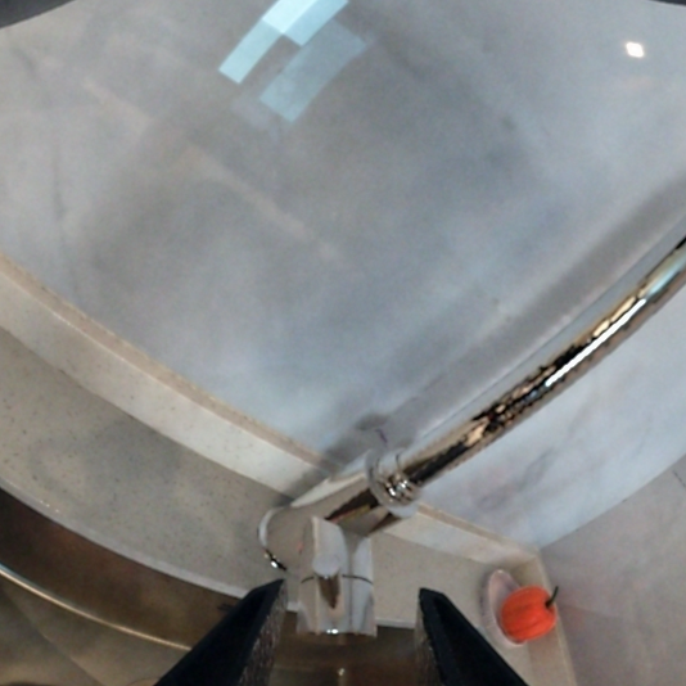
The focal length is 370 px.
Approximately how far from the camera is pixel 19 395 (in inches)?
6.23

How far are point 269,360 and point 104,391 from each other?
0.370ft

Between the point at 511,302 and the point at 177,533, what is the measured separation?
0.761ft

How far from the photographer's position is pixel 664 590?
22.5 cm

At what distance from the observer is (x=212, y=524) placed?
0.20m

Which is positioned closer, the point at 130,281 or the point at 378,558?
the point at 130,281

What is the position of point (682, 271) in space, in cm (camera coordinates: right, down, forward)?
(14.0, -3.2, 10.4)

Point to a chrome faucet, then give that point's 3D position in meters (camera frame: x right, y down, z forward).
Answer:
(326,606), at (-0.007, 0.105, 0.121)

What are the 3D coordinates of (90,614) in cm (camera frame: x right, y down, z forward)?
(-25.0, 25.8, 22.7)

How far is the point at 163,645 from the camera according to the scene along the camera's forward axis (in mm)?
255

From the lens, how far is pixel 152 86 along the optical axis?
12.0 cm

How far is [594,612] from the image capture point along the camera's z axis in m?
0.28

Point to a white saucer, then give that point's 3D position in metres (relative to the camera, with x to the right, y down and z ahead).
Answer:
(492, 583), at (0.177, 0.284, 0.345)

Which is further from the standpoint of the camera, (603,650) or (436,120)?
(603,650)

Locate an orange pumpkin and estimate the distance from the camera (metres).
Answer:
(523, 610), 0.283 metres

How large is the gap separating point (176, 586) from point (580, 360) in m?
0.26

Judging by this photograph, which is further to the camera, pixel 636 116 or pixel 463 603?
pixel 463 603

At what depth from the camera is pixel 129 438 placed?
0.20m

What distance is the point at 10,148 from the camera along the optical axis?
0.400 feet

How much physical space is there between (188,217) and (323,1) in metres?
0.12
